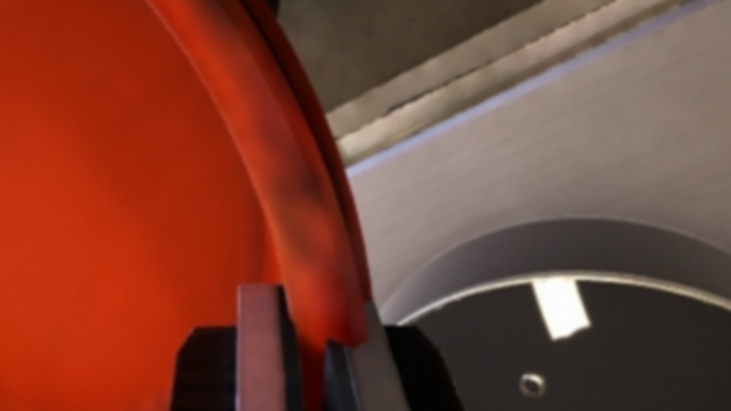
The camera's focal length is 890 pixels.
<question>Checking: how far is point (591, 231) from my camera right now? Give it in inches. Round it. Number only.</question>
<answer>16</answer>
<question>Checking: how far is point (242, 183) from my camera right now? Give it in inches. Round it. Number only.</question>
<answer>6</answer>
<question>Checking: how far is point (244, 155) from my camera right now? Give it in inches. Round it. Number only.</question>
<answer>4</answer>
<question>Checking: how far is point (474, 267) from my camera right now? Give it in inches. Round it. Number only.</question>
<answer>16</answer>
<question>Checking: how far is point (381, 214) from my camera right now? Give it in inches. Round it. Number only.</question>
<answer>19</answer>
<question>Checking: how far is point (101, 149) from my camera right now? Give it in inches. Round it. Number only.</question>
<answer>6</answer>
